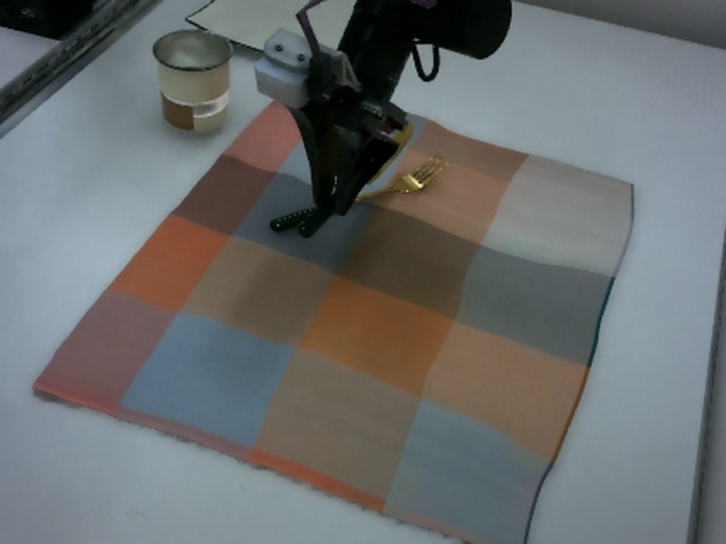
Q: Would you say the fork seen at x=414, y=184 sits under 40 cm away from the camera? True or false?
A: False.
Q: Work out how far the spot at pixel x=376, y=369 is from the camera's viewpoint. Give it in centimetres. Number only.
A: 74.0
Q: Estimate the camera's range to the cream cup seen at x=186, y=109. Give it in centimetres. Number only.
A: 93.3
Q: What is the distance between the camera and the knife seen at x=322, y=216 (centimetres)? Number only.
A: 79.9
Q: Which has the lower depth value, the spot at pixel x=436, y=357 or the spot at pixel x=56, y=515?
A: spot at pixel x=56, y=515
